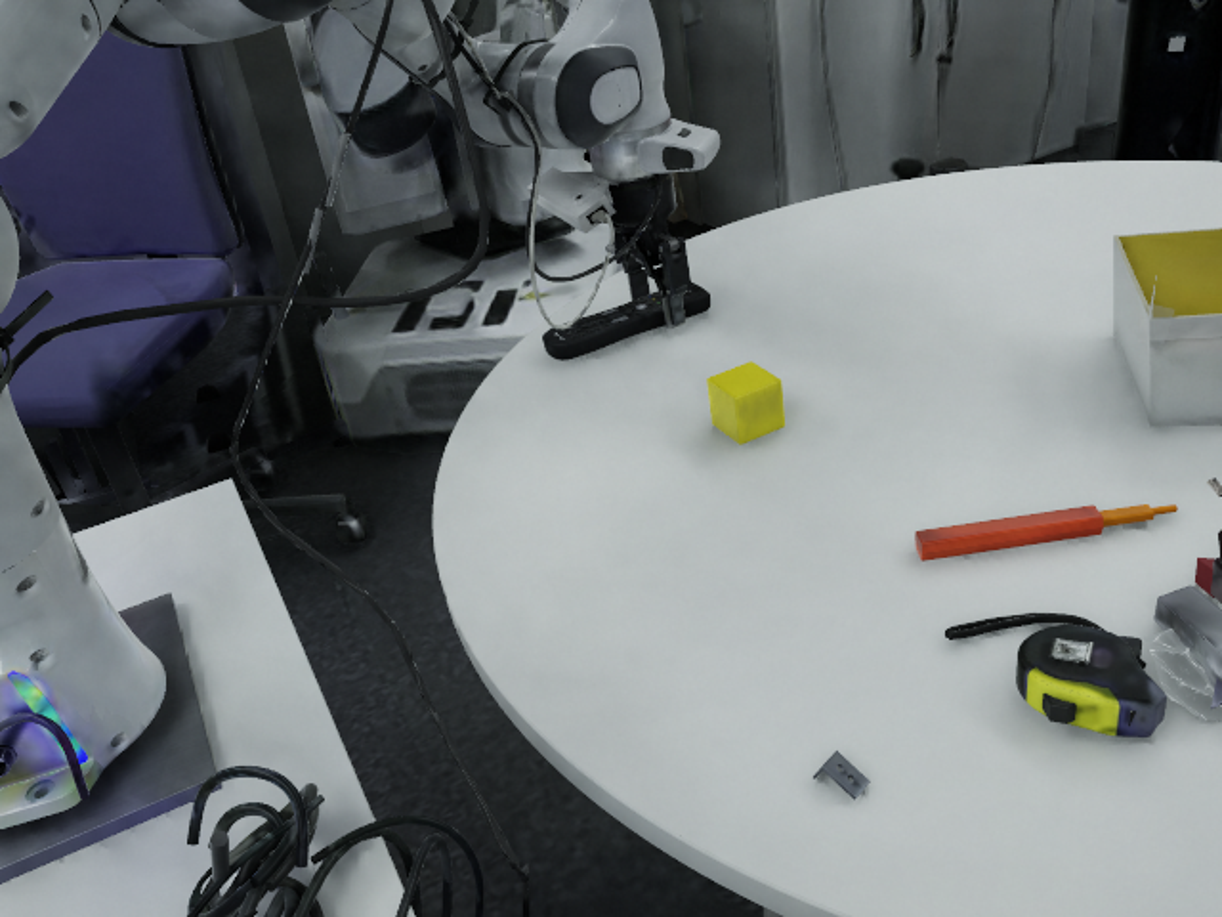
Q: How wide does the yellow block measure? Report lengths in cm.
A: 7.4
